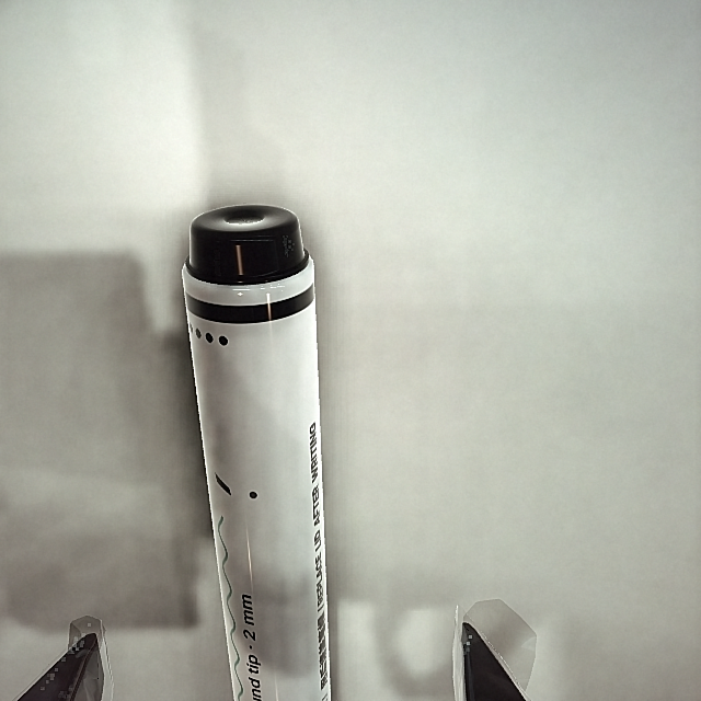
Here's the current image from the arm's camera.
lateral/vertical alignment correction for the spot at pixel (210, 456)
[inches] A rough figure will do.
0 inches to the left, then 1 inch up

How far apart are the jaw tips and the marker at pixel (282, 496) (inches)? A rough figure will do.
about 1 inch

